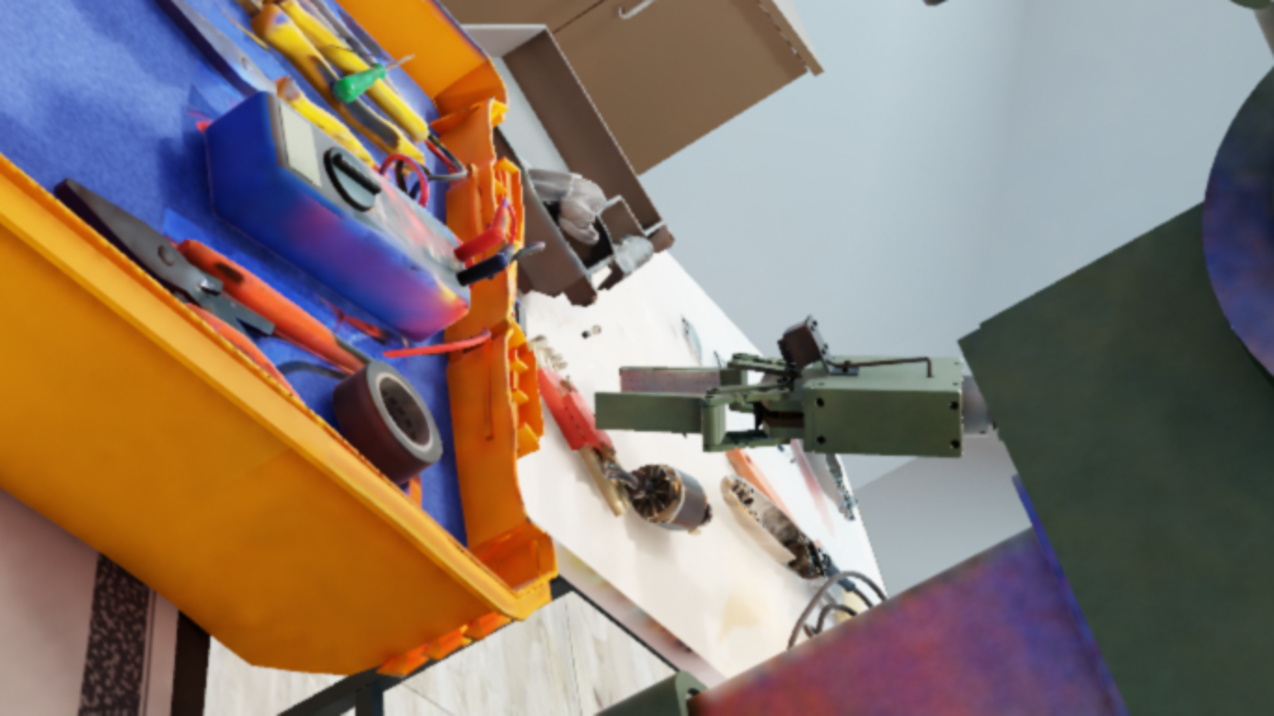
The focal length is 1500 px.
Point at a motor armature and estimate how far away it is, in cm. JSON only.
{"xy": [657, 490], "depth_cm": 98.9}
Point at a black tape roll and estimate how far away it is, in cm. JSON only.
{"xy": [397, 449], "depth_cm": 63.6}
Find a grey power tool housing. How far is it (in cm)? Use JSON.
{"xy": [761, 521], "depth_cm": 120.4}
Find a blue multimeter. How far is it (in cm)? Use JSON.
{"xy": [313, 179], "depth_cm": 66.3}
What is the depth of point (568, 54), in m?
2.877
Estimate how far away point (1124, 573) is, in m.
0.460
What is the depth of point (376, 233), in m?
0.693
